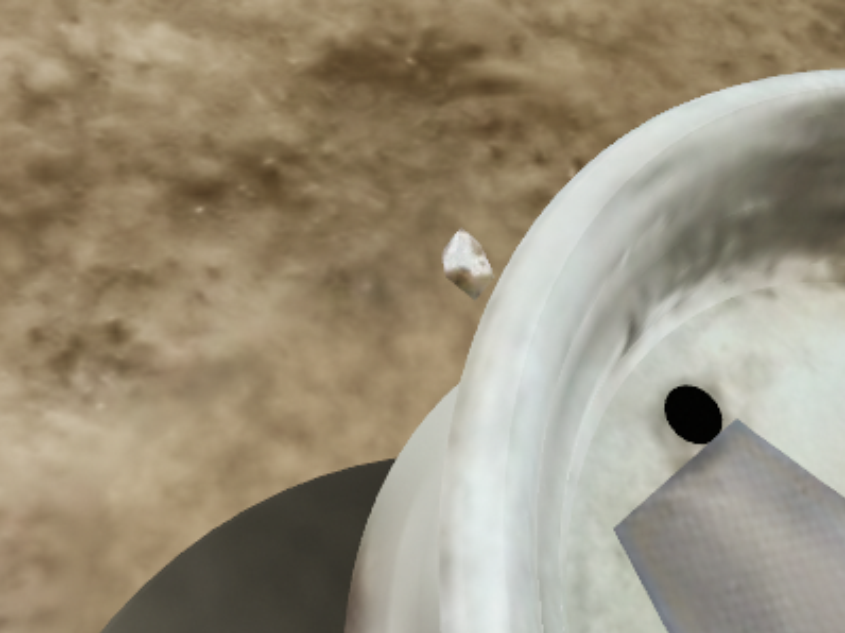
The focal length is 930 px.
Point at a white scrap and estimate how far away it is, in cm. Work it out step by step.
Pixel: (468, 264)
Opposite edges: (446, 246), (490, 282)
Span in the image = √((490 - 446)² + (282 - 246)²) = 57 px
Actual span ≈ 3.2 cm
Depth = focal length × actual span / span in the image = 930 × 3.2 / 57 = 52.2 cm
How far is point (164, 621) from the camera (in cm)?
20.1
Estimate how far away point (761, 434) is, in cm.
17.3
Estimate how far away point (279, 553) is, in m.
0.212
